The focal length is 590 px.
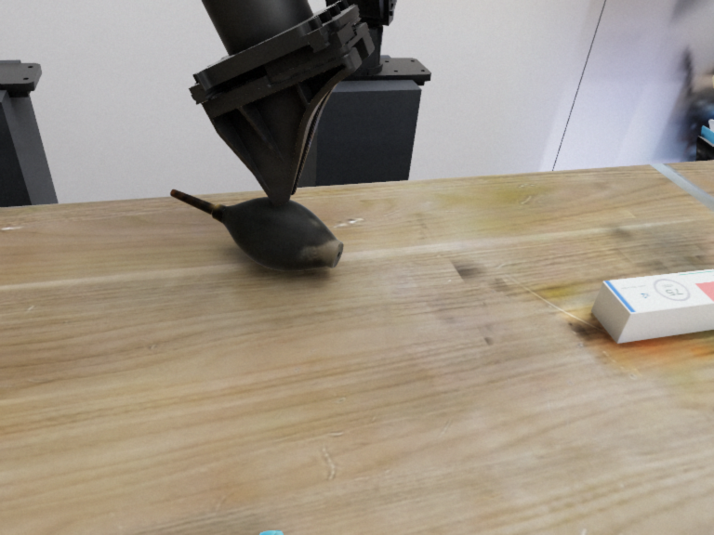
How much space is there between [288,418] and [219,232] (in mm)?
197

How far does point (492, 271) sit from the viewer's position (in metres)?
0.468

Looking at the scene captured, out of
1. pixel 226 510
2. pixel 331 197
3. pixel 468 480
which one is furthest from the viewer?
pixel 331 197

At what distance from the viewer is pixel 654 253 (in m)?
0.508

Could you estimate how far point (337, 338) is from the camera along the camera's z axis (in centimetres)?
39.4

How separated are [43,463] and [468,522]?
22.0 cm

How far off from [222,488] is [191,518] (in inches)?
0.83

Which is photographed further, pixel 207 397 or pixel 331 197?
pixel 331 197

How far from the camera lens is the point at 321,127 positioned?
777mm

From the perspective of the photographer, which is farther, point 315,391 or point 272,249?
point 272,249

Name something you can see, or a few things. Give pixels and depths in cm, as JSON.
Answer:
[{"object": "toothpaste box", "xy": [684, 310], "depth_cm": 40.7}, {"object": "black air blower", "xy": [272, 238], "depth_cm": 41.4}]

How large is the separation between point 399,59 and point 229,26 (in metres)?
0.559

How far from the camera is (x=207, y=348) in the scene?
37.8 centimetres

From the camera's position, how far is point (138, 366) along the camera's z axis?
1.186 feet

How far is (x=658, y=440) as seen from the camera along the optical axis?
13.68 inches

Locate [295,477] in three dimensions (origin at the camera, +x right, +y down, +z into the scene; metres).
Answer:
(-0.032, 0.110, 0.309)

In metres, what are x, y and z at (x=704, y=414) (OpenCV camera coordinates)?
(0.216, 0.092, 0.366)

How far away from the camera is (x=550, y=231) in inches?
20.57
